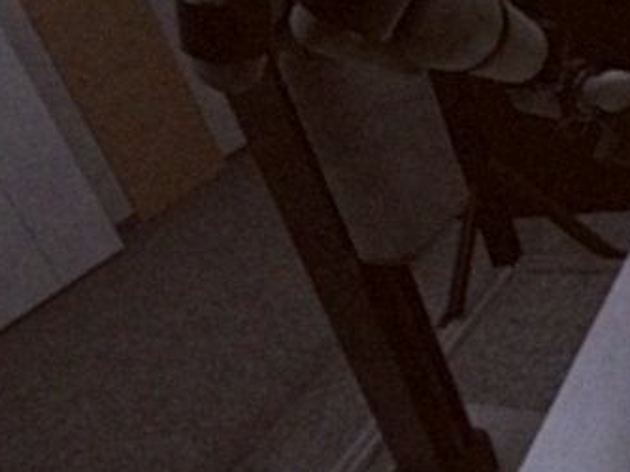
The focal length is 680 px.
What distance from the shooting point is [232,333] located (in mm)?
2544

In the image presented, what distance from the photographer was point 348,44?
44.9 cm

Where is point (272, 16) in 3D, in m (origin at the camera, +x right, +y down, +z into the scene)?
(-0.040, -0.218, 0.681)

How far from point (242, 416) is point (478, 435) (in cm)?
102.8

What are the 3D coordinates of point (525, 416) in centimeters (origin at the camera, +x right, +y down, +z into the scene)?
(39.3, 33.4, 122.6)

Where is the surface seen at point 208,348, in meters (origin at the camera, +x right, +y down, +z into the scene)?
(-0.386, 0.415, 2.511)

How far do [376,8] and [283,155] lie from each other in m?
0.481

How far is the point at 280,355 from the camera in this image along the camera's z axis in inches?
87.96

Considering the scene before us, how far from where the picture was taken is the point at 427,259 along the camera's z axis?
2440mm

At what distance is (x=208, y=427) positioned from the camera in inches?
79.29

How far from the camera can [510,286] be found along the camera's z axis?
2039 mm

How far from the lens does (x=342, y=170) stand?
790 mm

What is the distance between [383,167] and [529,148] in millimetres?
1642

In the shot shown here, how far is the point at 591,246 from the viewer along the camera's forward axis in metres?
1.900

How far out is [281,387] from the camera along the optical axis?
2.046 metres
